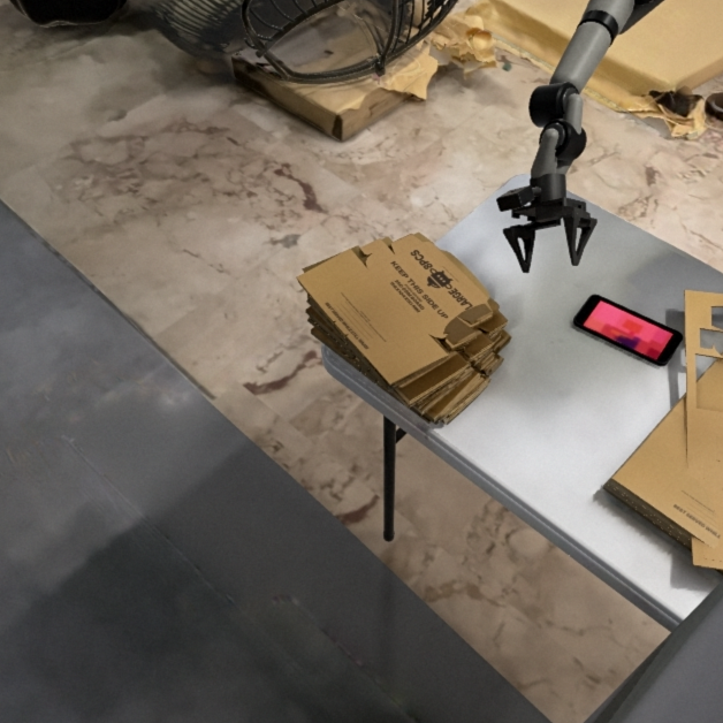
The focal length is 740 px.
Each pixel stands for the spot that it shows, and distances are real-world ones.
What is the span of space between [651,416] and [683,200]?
167.1 centimetres

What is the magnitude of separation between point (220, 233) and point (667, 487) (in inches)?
72.83

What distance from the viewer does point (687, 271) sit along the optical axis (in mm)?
1346

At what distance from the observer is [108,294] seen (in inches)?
93.60

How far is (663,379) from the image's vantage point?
47.38 inches

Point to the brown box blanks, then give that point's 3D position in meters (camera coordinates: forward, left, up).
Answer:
(385, 296), at (1.158, -0.036, 0.101)

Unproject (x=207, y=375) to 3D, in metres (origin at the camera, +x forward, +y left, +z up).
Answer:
(2.168, 0.450, -0.042)

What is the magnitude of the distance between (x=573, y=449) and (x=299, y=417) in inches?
41.95

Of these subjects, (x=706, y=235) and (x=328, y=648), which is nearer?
(x=328, y=648)

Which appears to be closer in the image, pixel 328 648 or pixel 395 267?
pixel 395 267

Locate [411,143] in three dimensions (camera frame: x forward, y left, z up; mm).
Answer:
(2802, -186, 811)

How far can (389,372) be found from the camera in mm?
1058

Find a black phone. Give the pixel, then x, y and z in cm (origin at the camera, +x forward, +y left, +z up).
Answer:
(662, 347), at (123.0, -49.4, 2.3)

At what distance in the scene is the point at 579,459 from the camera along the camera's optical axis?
3.666 feet

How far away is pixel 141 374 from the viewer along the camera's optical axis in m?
2.171

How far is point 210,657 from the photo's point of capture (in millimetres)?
1672

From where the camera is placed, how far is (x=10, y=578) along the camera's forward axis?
1.799 m

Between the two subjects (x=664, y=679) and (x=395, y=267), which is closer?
(x=664, y=679)

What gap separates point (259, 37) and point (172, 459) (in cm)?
144.7
